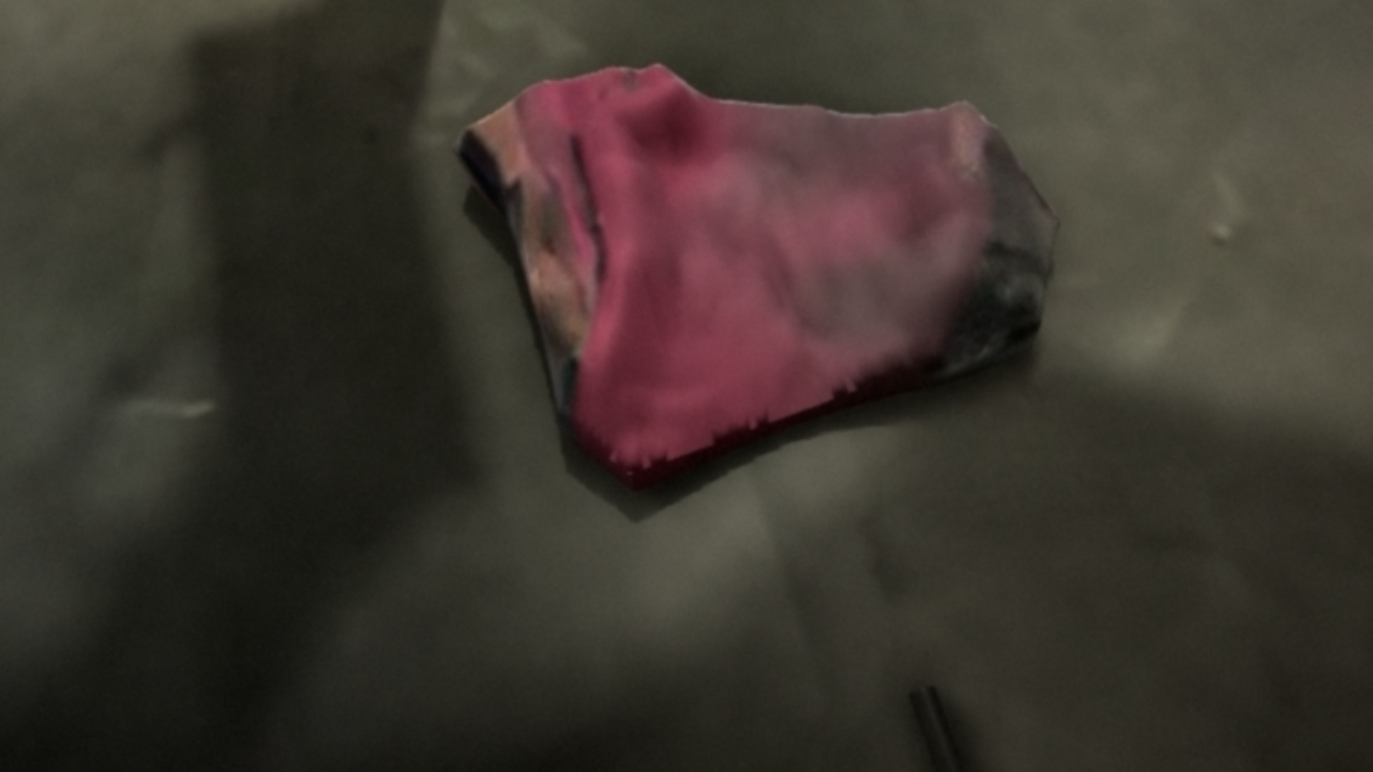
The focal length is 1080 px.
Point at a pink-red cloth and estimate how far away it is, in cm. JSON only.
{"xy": [799, 282], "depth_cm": 39.2}
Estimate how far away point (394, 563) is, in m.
0.39
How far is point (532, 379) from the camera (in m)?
0.41
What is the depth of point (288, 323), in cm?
43.6
